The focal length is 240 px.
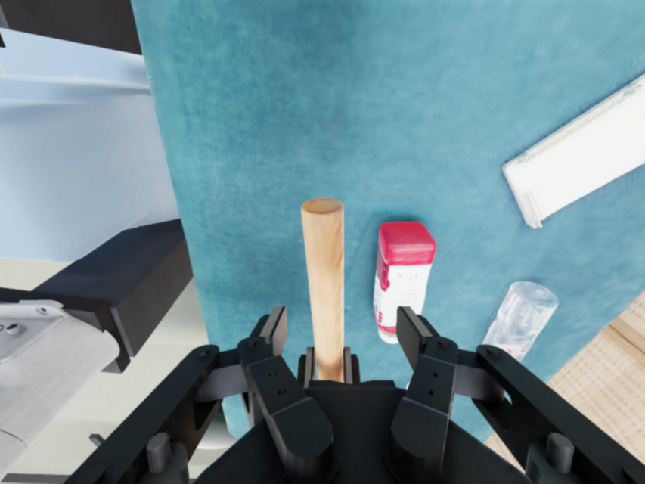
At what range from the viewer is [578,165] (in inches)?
10.51

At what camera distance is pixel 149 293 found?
50.3 centimetres

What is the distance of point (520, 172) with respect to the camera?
27.3 centimetres

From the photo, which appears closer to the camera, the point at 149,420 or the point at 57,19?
the point at 149,420

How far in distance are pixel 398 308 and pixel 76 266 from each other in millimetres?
609

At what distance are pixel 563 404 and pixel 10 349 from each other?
0.570 metres

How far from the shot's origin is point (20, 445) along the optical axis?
0.313 metres

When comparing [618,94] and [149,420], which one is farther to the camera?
[618,94]

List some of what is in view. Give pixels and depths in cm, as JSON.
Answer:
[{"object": "clear plastic water bottle", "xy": [515, 331], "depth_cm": 35.3}, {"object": "red juice bottle", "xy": [392, 286], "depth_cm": 29.8}, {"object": "white flat tray", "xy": [569, 159], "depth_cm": 26.4}, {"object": "wooden rolling stick", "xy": [324, 231], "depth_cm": 14.0}]

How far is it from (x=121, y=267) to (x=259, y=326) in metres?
0.510

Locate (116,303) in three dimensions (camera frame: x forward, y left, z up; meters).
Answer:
(0.423, 0.346, -0.105)

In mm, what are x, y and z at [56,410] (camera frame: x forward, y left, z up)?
(355, 374, -238)

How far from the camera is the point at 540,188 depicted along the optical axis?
0.282m

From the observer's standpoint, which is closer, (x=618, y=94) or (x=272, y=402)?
(x=272, y=402)

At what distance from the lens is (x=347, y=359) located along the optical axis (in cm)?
21.2

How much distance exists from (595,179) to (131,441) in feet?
1.464

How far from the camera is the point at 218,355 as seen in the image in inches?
4.11

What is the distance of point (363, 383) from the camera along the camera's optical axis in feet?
0.287
